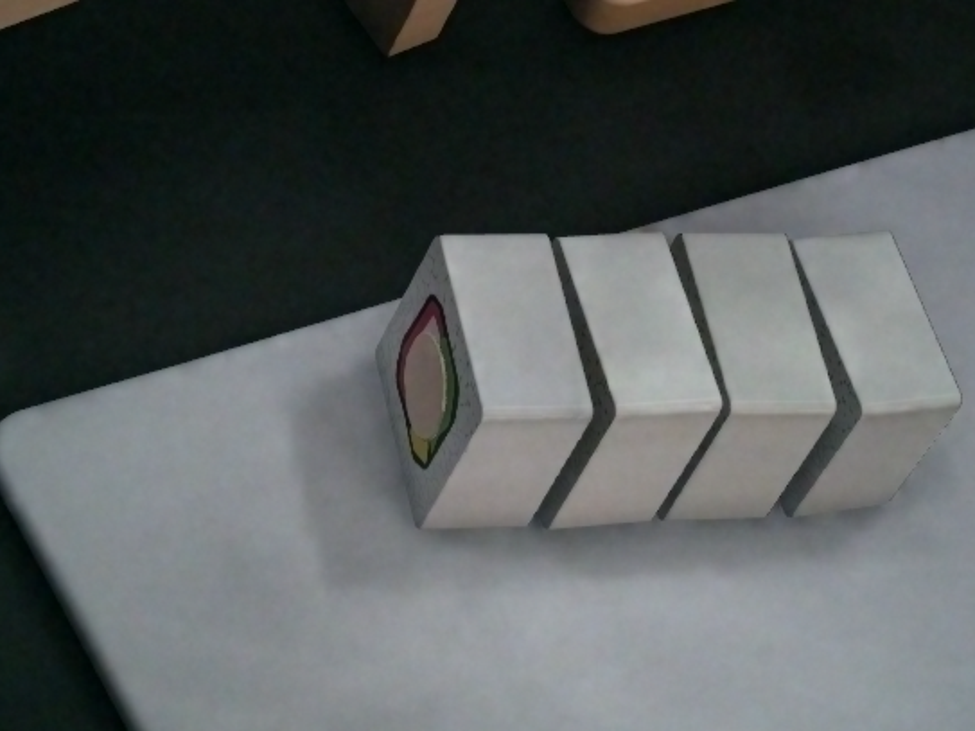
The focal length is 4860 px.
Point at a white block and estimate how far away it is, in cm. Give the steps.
Pixel: (627, 408)
Edges: (380, 383), (953, 375)
Size in the image = sqrt((953 - 380)**2 + (383 - 375)**2) = 573 px
Actual size ~ 10.0 cm
Distance from the camera = focal length * actual size / size in the image = 4860 * 10.0 / 573 = 84.8 cm
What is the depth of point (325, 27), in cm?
90.6
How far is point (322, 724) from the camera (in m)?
0.815
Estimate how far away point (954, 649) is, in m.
0.867
